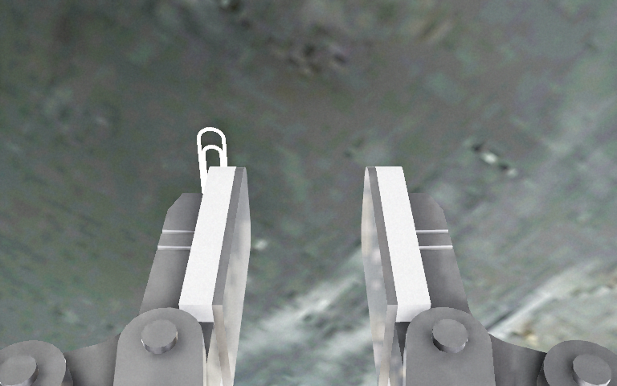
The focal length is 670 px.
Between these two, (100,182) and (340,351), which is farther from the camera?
(340,351)

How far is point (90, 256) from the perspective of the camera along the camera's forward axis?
0.700 feet

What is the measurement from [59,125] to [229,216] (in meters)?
0.086

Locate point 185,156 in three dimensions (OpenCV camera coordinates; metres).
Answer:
(-0.034, -0.010, 0.188)

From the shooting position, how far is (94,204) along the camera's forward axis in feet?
0.655

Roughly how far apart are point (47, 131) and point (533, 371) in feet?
0.460

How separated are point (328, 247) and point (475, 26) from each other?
0.082m

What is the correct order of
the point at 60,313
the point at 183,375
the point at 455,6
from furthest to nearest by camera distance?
the point at 60,313
the point at 455,6
the point at 183,375

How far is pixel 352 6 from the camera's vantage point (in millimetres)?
160

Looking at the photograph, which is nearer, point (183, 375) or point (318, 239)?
point (183, 375)

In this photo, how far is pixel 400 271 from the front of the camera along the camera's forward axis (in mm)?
108

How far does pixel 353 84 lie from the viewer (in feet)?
0.569

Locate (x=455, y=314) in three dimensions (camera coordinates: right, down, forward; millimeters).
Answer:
(22, 18, 100)

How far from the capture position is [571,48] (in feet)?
0.547

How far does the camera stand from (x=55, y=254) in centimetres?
21.3

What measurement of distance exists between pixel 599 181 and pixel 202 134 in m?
0.114

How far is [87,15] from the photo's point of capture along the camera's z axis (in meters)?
0.161
